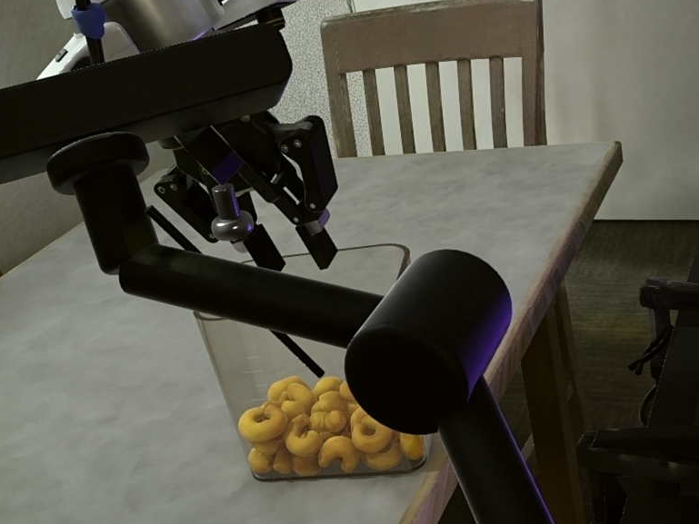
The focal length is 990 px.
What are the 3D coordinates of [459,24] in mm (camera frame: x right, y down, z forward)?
(189, -408, 1712)

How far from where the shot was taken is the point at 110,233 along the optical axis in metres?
0.381

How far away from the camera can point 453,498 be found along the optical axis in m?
1.914

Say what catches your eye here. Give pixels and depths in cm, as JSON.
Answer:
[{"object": "chair", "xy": [382, 37], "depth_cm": 178.9}]

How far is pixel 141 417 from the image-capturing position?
920 millimetres

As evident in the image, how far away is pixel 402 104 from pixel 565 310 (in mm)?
475

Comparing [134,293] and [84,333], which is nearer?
[134,293]

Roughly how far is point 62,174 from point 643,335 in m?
2.087

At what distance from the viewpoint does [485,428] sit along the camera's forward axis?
318mm

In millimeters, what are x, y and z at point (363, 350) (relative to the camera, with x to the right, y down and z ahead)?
(4, 29, 326)

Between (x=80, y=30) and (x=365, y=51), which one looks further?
(x=365, y=51)

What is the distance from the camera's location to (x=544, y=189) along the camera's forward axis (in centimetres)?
121.7

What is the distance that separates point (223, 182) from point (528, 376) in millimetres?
789

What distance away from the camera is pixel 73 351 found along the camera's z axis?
1.081 m

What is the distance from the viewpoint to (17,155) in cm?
38.4

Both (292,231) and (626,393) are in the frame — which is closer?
(292,231)

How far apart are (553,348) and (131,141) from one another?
83.9 centimetres

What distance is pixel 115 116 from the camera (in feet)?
1.292
